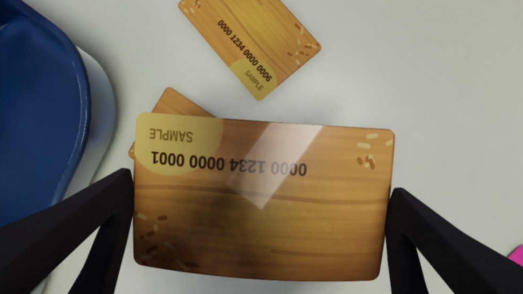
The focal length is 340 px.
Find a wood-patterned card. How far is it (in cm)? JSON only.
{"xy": [242, 35], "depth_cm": 22.0}
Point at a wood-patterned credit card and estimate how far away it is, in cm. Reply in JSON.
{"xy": [261, 203], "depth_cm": 10.8}
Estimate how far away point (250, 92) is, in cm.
21.7
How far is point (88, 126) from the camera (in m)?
0.160
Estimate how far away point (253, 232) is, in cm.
10.8
